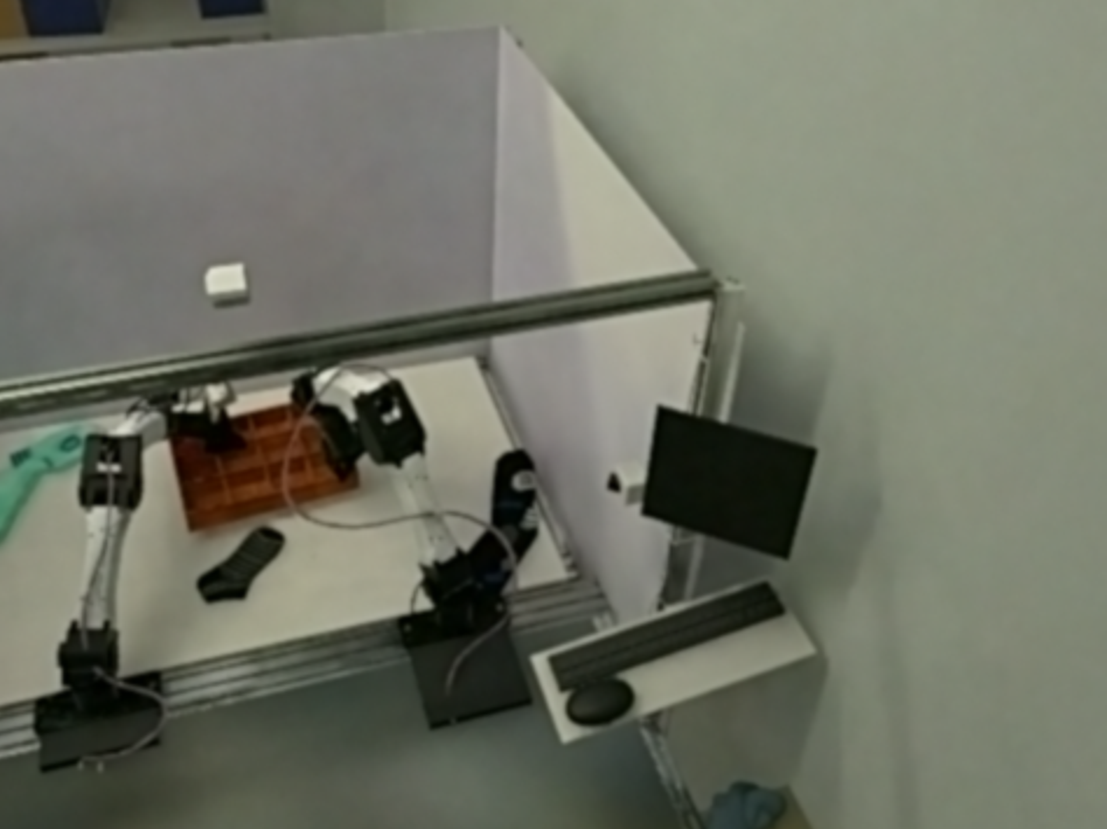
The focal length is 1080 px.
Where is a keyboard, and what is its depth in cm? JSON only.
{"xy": [664, 641], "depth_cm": 156.6}
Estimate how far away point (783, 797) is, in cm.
172.0
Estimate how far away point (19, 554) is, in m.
2.085
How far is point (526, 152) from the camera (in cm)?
212.1
